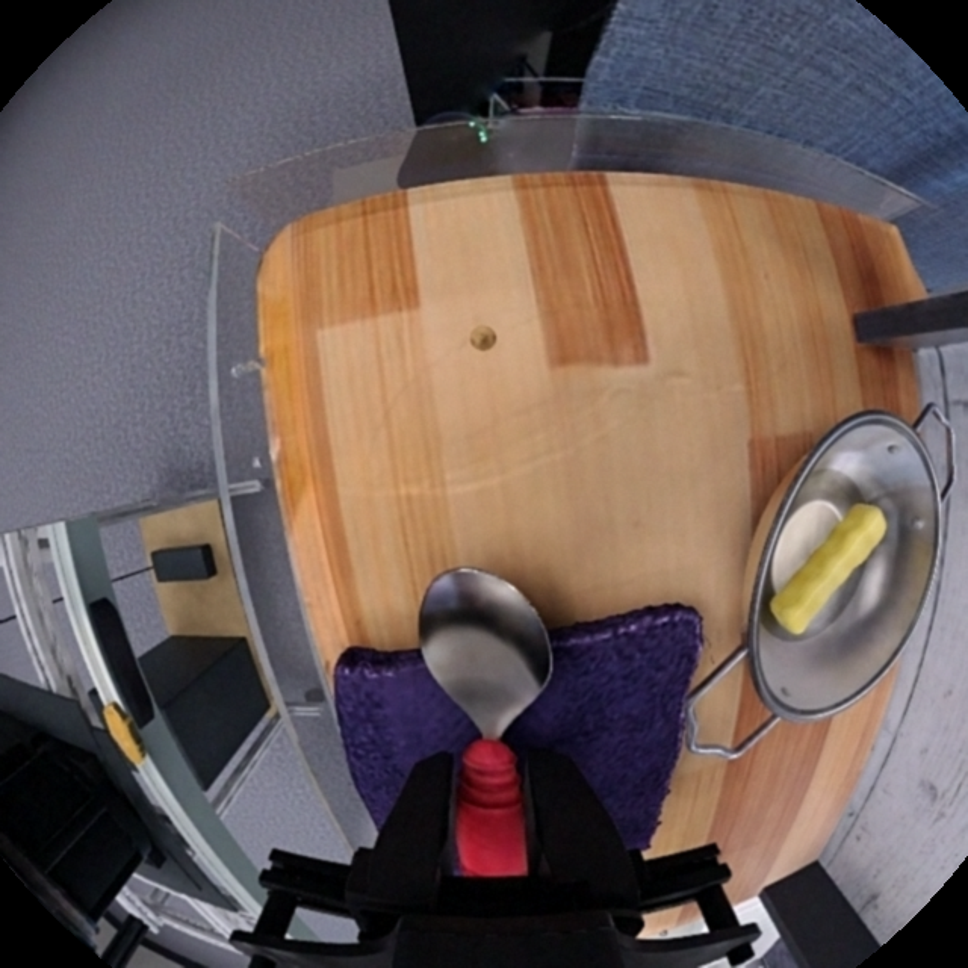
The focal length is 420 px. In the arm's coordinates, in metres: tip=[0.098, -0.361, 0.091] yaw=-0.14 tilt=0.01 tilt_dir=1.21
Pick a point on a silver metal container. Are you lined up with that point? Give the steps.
Silver metal container: pixel (850, 634)
Where the gripper would land: (489, 754)
Offset right in the image: about 0.134 m
Offset up in the image: about 0.026 m
Image right, in the arm's axes = (cos(yaw), sin(yaw)) = (cos(-0.14), sin(-0.14)) = (0.990, -0.140)
Image up, in the arm's axes = (-sin(yaw), cos(yaw)) = (0.140, 0.990)
Move = offset right * image right + offset up * image up = 0.134 * (0.990, -0.140) + 0.026 * (0.140, 0.990) = (0.136, 0.007) m
New position = tip + move = (0.098, -0.361) + (0.136, 0.007) = (0.234, -0.354) m
Length of the move = sqrt(0.136^2 + 0.007^2) = 0.136 m
Lined up (within 0.02 m)? 0.136 >= 0.02, so no
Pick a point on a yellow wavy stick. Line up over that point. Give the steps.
Yellow wavy stick: pixel (850, 551)
Where the gripper would land: (489, 754)
Offset right in the image: about 0.117 m
Offset up in the image: about 0.060 m
Image right, in the arm's axes = (cos(yaw), sin(yaw)) = (cos(-0.14), sin(-0.14)) = (0.990, -0.140)
Image up, in the arm's axes = (-sin(yaw), cos(yaw)) = (0.140, 0.990)
Move = offset right * image right + offset up * image up = 0.117 * (0.990, -0.140) + 0.060 * (0.140, 0.990) = (0.124, 0.043) m
New position = tip + move = (0.098, -0.361) + (0.124, 0.043) = (0.222, -0.318) m
Length of the move = sqrt(0.124^2 + 0.043^2) = 0.131 m
Lined up already (within 0.02 m)? 0.131 >= 0.02, so no
